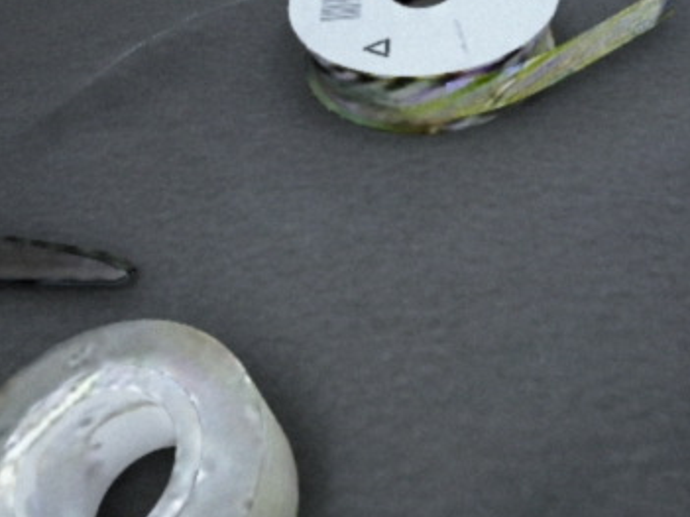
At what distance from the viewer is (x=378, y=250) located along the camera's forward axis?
6.15 inches

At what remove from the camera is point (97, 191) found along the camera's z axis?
0.186 m

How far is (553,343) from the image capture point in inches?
5.16

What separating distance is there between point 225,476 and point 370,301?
58 mm

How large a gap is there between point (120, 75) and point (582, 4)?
15.7 cm

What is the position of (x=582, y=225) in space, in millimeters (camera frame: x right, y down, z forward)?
(58, -8, 150)

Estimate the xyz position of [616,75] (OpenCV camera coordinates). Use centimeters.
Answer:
(8.2, -5.5, 18.0)

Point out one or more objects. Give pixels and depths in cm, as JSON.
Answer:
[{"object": "clear tape roll", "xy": [219, 506], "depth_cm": 9.8}, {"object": "ribbon spool", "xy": [364, 12], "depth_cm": 18.1}]

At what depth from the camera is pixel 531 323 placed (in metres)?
0.135

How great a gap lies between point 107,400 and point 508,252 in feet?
0.300

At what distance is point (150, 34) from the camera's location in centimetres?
23.1

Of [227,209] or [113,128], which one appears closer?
[227,209]

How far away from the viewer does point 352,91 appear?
0.584 feet

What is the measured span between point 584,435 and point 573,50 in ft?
0.352

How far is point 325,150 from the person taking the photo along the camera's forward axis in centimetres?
18.1

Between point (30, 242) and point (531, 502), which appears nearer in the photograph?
point (531, 502)

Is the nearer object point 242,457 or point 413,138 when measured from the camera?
point 242,457

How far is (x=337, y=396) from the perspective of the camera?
0.445ft
